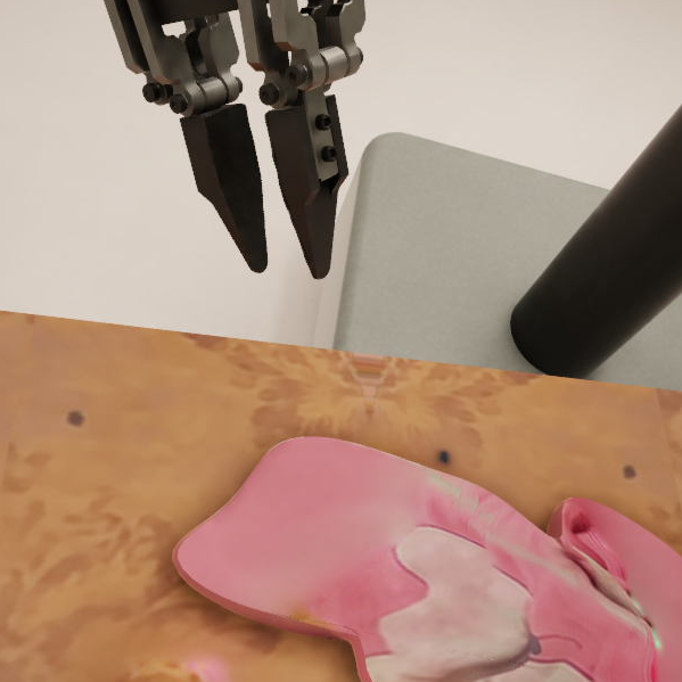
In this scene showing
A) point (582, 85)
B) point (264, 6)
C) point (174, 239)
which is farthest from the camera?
point (582, 85)

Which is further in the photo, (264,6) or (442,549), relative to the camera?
(442,549)

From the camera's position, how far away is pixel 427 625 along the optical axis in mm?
318

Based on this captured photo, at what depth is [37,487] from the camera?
13.26 inches

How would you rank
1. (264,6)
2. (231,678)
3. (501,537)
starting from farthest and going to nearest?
(501,537)
(231,678)
(264,6)

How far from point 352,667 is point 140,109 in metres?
1.262

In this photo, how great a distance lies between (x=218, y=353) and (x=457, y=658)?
173mm

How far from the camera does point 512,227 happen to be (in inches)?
44.76

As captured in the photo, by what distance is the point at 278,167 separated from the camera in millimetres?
265

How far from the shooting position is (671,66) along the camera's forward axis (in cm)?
185.6

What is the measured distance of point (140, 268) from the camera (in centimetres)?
126.5

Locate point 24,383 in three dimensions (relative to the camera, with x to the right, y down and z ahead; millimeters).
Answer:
(-140, 19, 358)

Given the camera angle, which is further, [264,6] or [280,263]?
[280,263]

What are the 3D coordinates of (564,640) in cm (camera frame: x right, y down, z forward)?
(8.7, 11.7, 32.1)

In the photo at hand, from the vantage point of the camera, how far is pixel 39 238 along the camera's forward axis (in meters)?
1.246

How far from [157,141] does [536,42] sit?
2.881ft

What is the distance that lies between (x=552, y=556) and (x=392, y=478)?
0.076 metres

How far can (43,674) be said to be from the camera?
304mm

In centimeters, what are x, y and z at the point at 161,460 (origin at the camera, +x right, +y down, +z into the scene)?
(-7.9, 5.2, 35.6)

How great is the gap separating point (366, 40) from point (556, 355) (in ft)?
3.037

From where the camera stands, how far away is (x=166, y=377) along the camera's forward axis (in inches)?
14.80

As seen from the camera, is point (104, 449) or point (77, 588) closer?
point (77, 588)

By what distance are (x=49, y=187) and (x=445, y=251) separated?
25.59 inches
